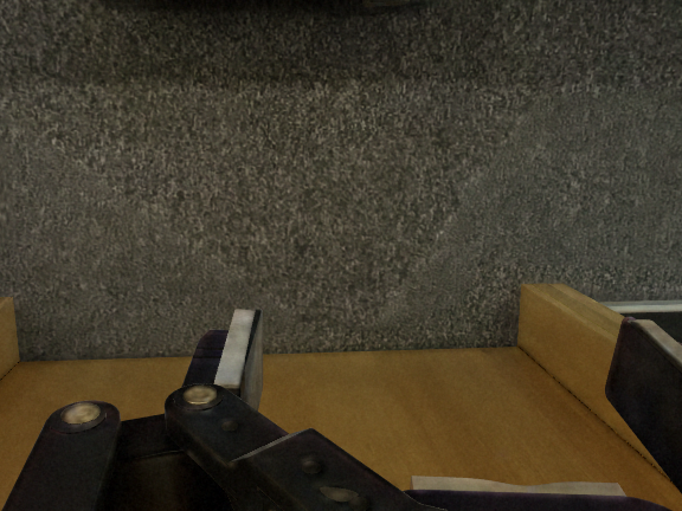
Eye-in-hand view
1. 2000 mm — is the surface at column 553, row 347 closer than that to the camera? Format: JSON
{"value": true}
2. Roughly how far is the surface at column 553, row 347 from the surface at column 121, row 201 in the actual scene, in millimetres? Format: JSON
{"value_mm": 757}
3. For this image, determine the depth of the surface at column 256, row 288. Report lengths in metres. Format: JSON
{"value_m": 1.125}
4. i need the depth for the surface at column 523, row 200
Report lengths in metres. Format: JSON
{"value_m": 1.150}
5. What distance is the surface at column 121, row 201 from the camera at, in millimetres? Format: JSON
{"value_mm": 1066}
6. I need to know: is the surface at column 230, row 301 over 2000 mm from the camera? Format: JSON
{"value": false}
